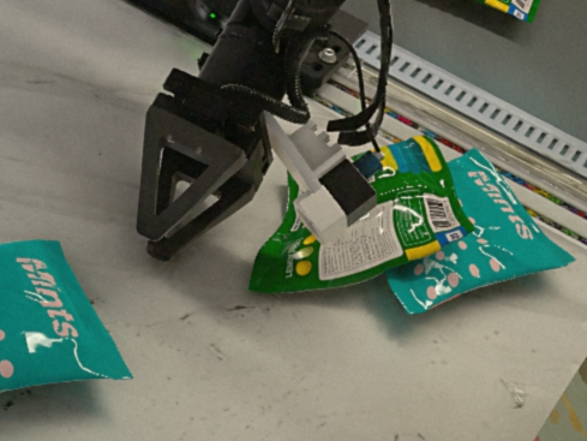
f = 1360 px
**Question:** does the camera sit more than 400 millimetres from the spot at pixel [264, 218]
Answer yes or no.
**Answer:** yes

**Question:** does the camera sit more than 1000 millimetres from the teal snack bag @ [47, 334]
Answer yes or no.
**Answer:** no

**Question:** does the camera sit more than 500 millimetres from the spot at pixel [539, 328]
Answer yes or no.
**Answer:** yes

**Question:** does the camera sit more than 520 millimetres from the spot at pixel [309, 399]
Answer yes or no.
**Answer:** yes

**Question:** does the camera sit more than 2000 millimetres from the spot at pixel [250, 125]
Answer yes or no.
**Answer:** no

